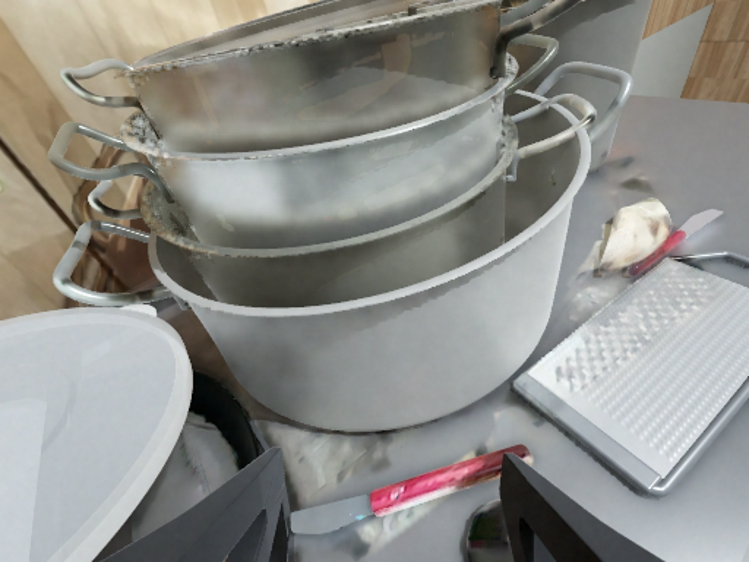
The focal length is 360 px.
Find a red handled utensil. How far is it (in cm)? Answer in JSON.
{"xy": [480, 470], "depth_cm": 24.2}
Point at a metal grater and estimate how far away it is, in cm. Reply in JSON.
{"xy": [661, 378], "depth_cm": 27.5}
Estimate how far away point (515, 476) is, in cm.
8.8
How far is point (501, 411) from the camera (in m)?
0.285
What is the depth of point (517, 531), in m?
0.087
